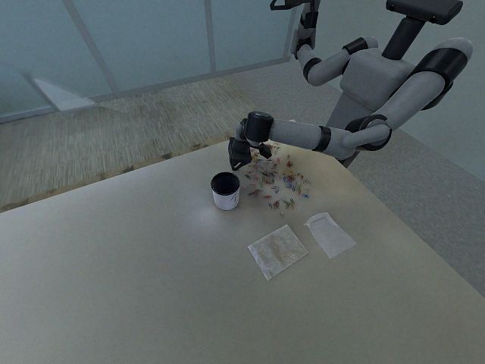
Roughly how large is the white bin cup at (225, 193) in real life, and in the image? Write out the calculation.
Actual size ≈ 12.3 cm
Edge pixels: (225, 172), (225, 210)
Size in pixels = 210 − 172 = 38 px
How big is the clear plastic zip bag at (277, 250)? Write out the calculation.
Actual size ≈ 14.2 cm
Edge pixels: (257, 263), (297, 238)
Size in pixels = √((297 − 257)² + (263 − 238)²) = 47 px
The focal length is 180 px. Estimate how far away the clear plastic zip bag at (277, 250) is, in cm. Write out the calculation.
Distance = focal length × actual size ÷ size in pixels = 180 × 14.2 ÷ 47 = 54.4 cm
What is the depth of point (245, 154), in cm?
57.4
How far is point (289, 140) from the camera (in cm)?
43.0
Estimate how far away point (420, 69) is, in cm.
43.3
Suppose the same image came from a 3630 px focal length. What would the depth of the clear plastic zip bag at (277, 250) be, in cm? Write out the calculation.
Distance = focal length × actual size ÷ size in pixels = 3630 × 14.2 ÷ 47 = 1096.7 cm
